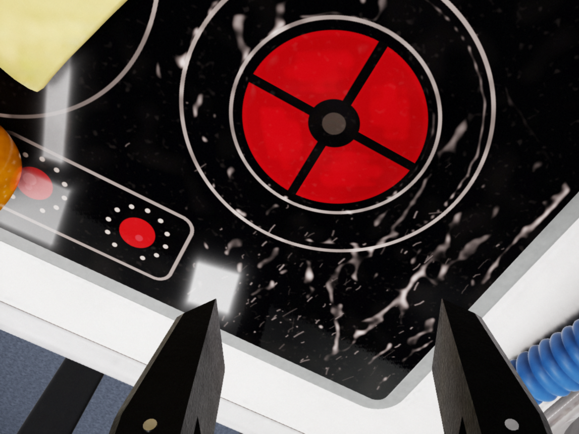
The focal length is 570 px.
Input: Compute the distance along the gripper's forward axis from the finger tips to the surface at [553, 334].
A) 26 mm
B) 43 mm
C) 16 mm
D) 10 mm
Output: B
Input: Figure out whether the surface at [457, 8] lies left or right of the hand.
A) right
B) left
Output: A
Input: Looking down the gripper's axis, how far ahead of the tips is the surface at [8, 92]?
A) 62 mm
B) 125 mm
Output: A
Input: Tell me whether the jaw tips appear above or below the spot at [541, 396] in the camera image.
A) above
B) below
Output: A
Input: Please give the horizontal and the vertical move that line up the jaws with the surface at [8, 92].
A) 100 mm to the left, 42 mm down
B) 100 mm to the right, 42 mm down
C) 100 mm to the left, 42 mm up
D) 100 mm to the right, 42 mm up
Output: C
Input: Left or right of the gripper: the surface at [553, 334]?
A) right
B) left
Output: A
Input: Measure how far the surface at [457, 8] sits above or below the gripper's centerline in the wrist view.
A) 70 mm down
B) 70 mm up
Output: B
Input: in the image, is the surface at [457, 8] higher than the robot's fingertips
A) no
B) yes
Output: B
